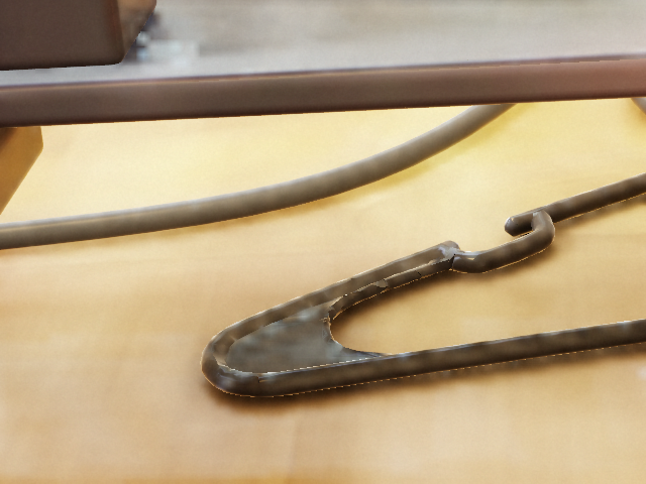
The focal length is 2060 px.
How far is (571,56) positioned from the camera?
19.97 inches

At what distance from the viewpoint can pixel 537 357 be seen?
1.899 feet

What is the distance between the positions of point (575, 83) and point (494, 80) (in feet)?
0.066

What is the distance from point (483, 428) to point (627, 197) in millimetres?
158

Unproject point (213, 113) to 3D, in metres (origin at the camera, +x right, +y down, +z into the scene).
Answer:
(-0.028, -0.033, 0.520)

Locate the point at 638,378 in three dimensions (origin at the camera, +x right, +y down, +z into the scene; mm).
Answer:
(87, 38, 565)

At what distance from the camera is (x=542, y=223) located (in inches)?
25.68

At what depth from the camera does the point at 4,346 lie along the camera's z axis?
619mm

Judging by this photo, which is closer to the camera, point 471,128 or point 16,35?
point 16,35

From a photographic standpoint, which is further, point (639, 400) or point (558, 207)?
point (558, 207)

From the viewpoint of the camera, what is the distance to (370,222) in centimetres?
68.6

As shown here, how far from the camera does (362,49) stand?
1.726 ft

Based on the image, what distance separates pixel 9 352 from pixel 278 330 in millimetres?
82

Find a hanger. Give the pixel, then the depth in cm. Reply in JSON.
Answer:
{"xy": [286, 352], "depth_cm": 58.7}

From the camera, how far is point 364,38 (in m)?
0.535

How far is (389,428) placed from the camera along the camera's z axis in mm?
551

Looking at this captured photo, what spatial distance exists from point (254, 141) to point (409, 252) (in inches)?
5.02

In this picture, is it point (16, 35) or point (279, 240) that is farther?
point (279, 240)
